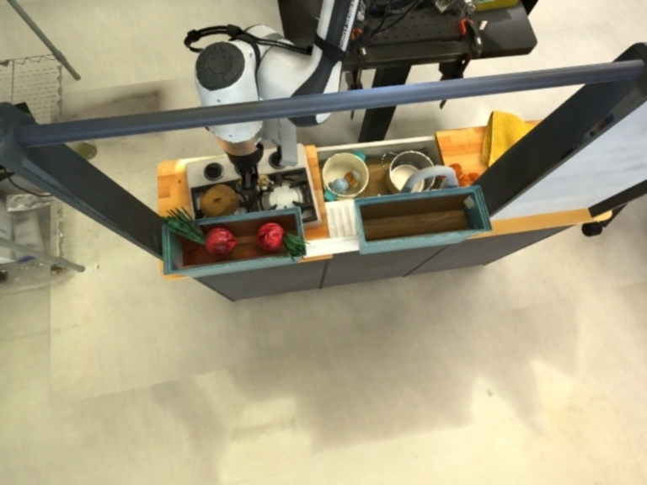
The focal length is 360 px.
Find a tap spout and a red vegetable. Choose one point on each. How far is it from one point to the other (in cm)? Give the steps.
Tap spout: at (414, 178), depth ≈ 69.7 cm
Red vegetable: at (223, 238), depth ≈ 67.8 cm
Gap across the image ≈ 38.4 cm
Depth gap = 69.7 - 67.8 = 1.9 cm
Distance = √(gap across the image² + depth gap²) = √(38.4² + 1.9²) = 38.4 cm
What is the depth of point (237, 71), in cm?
48.4
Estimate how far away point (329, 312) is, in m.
1.384
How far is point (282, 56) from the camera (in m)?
0.530
